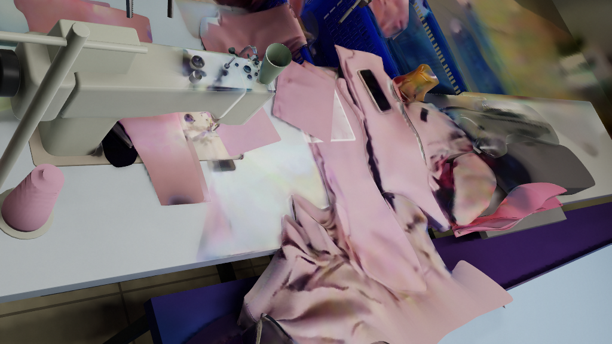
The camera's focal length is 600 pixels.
Is it the case that the black phone at [366, 76] lies farther from the camera than pixel [149, 151]? Write 1 for yes and 0 for no.
=> 1
Is it the case that pixel [373, 62] lies farther from the camera than pixel [349, 14]? Write 1 for yes and 0 for no.
=> 0
Is it the case that pixel [391, 40] lies farther from the camera than pixel [306, 200]? Write 1 for yes and 0 for no.
=> 1
Is it the case that pixel [376, 91] lies farther from the camera than pixel [343, 233]? Write 1 for yes and 0 for no.
=> 1
